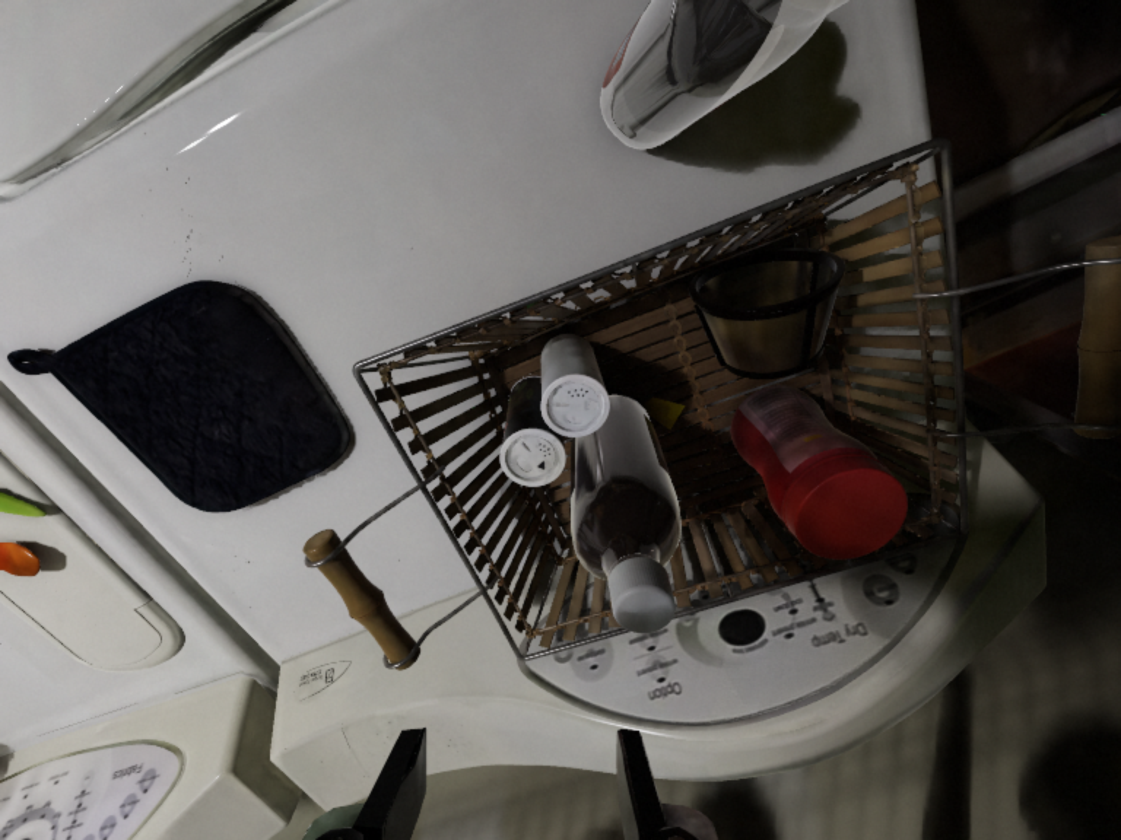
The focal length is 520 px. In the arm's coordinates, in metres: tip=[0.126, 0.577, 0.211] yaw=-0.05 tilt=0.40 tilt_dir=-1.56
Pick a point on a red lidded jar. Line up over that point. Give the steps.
Red lidded jar: at (775, 416)
Going straight down, the gripper lands at: (535, 463)
Error right in the image ≈ 0.167 m
Error up in the image ≈ 0.009 m
Image right, in the arm's axes = (cos(yaw), sin(yaw)) = (cos(-0.05), sin(-0.05)) = (0.999, -0.050)
Image up, in the arm's axes = (-sin(yaw), cos(yaw)) = (0.050, 0.999)
Move = error right × image right + error up × image up = 0.167 × (0.999, -0.050) + 0.009 × (0.050, 0.999) = (0.167, 0.001) m
Target = tip + move = (0.126, 0.577) + (0.167, 0.001) = (0.293, 0.578) m
Distance to move = √(0.167² + 0.001²) = 0.167 m
Lined up before the move (within 0.02 m)? 0.167 ≥ 0.02, so no
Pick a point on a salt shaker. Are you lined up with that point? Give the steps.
Salt shaker: at (569, 365)
Going straight down, the gripper lands at: (535, 463)
Error right in the image ≈ 0.021 m
Error up in the image ≈ 0.057 m
Image right, in the arm's axes = (cos(yaw), sin(yaw)) = (cos(-0.05), sin(-0.05)) = (0.999, -0.050)
Image up, in the arm's axes = (-sin(yaw), cos(yaw)) = (0.050, 0.999)
Move = error right × image right + error up × image up = 0.021 × (0.999, -0.050) + 0.057 × (0.050, 0.999) = (0.024, 0.056) m
Target = tip + move = (0.126, 0.577) + (0.024, 0.056) = (0.150, 0.633) m
Distance to move = √(0.024² + 0.056²) = 0.061 m
Lined up (within 0.02 m)? 0.061 ≥ 0.02, so no
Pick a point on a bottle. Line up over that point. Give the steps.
Bottle: at (615, 516)
Going straight down, the gripper lands at: (535, 463)
Error right in the image ≈ 0.043 m
Error up in the image ≈ -0.002 m
Image right, in the arm's axes = (cos(yaw), sin(yaw)) = (cos(-0.05), sin(-0.05)) = (0.999, -0.050)
Image up, in the arm's axes = (-sin(yaw), cos(yaw)) = (0.050, 0.999)
Move = error right × image right + error up × image up = 0.043 × (0.999, -0.050) + (-0.002) × (0.050, 0.999) = (0.043, -0.004) m
Target = tip + move = (0.126, 0.577) + (0.043, -0.004) = (0.169, 0.573) m
Distance to move = √(0.043² + (-0.004)²) = 0.043 m
Lined up before the move (within 0.02 m)? 0.043 ≥ 0.02, so no
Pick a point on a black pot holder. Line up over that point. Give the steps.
Black pot holder: at (243, 385)
Going straight down, the gripper lands at: (535, 463)
Error right in the image ≈ -0.215 m
Error up in the image ≈ 0.021 m
Image right, in the arm's axes = (cos(yaw), sin(yaw)) = (cos(-0.05), sin(-0.05)) = (0.999, -0.050)
Image up, in the arm's axes = (-sin(yaw), cos(yaw)) = (0.050, 0.999)
Move = error right × image right + error up × image up = -0.215 × (0.999, -0.050) + 0.021 × (0.050, 0.999) = (-0.214, 0.032) m
Target = tip + move = (0.126, 0.577) + (-0.214, 0.032) = (-0.088, 0.609) m
Distance to move = √((-0.214)² + 0.032²) = 0.216 m
Lined up before the move (within 0.02 m)? 0.216 ≥ 0.02, so no
